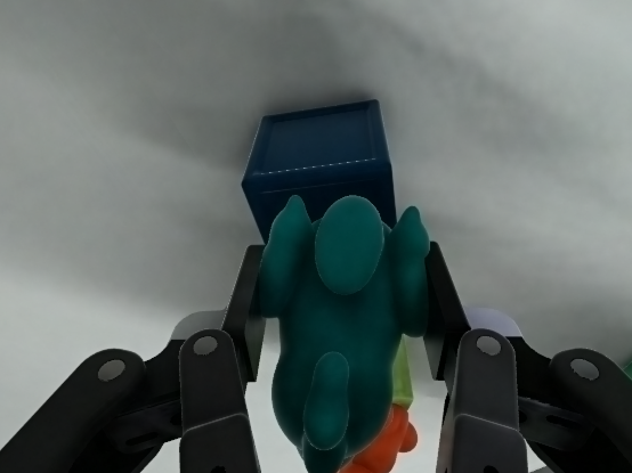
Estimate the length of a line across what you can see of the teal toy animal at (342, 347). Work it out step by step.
Actual size ≈ 6.8 cm
Edge pixels: (340, 469), (345, 196)
Size in the image = √((345 - 340)² + (469 - 196)²) = 273 px
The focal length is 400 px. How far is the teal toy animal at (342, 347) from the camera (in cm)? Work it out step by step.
Depth = focal length · actual size / size in the image = 400 · 6.8 / 273 = 10.0 cm
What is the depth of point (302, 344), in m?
0.105
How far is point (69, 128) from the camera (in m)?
0.187
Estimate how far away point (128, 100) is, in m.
0.178
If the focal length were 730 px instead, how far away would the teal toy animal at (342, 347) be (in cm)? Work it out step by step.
Depth = focal length · actual size / size in the image = 730 · 6.8 / 273 = 18.2 cm
